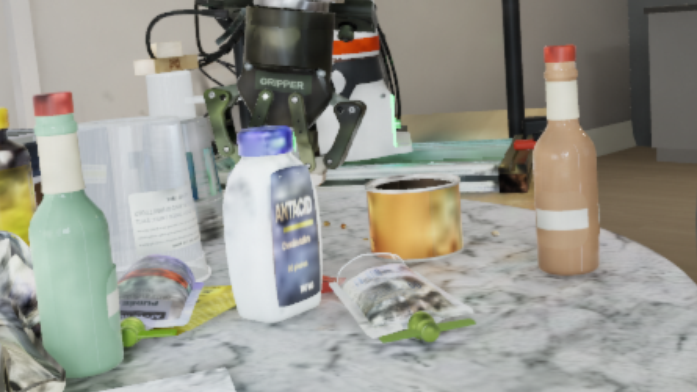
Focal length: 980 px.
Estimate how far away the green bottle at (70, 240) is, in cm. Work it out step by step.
Real span ≈ 16.2 cm
Opposite edges: (54, 116), (88, 376)
Apparent span = √((88 − 54)² + (376 − 116)²) = 262 px
Distance from the camera = focal length × real span ÷ apparent span = 980 × 16.2 ÷ 262 = 60.6 cm
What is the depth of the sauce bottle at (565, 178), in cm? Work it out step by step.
Real span ≈ 16.4 cm
Opposite edges: (560, 63), (570, 275)
Apparent span = √((570 − 560)² + (275 − 63)²) = 212 px
Distance from the camera = focal length × real span ÷ apparent span = 980 × 16.4 ÷ 212 = 75.8 cm
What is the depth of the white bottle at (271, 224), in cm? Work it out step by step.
Real span ≈ 11.8 cm
Opposite edges: (265, 156), (281, 321)
Apparent span = √((281 − 265)² + (321 − 156)²) = 166 px
Distance from the camera = focal length × real span ÷ apparent span = 980 × 11.8 ÷ 166 = 69.7 cm
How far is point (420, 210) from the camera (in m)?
0.836
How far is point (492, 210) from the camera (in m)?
1.038
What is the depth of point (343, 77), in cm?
134.6
